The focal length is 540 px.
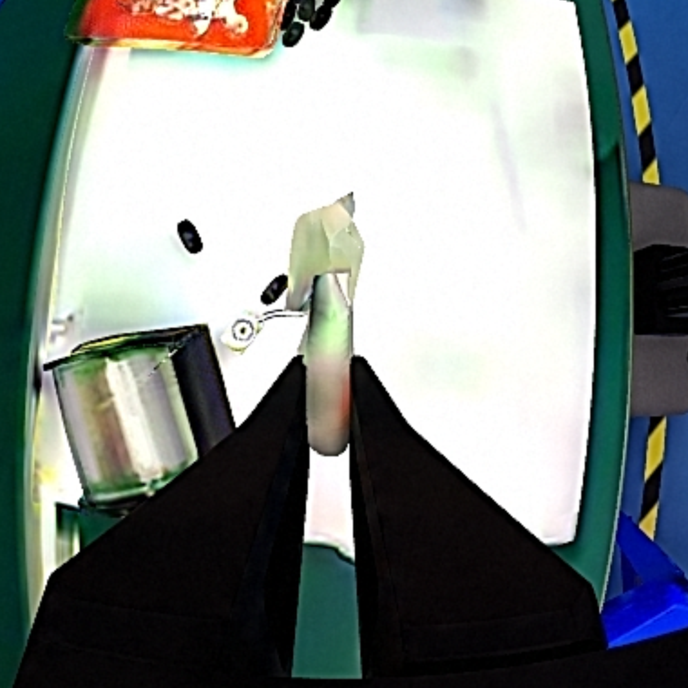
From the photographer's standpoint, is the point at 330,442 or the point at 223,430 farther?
the point at 223,430

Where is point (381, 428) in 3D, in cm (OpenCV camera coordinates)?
(0.6, 1.3, 8.0)

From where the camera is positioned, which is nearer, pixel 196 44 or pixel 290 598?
pixel 290 598

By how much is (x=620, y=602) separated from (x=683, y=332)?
0.474 m

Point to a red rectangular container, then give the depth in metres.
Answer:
[104,13], 0.299 metres

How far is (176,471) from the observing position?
0.228 meters

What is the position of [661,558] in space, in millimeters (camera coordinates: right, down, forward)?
(531, 375, 758)

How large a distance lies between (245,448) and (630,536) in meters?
1.003

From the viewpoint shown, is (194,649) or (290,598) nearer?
(194,649)

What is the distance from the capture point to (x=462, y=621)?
4.2cm

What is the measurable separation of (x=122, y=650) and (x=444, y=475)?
4.3cm

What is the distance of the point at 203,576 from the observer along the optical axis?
0.157 feet

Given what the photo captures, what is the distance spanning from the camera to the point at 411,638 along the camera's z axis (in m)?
0.041

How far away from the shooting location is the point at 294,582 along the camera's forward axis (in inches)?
3.66

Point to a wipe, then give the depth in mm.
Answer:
(337, 250), 125 mm

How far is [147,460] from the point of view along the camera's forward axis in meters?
0.221

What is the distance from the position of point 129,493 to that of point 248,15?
0.296m

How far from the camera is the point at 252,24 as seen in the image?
304 mm

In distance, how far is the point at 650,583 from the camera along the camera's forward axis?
71.1 cm
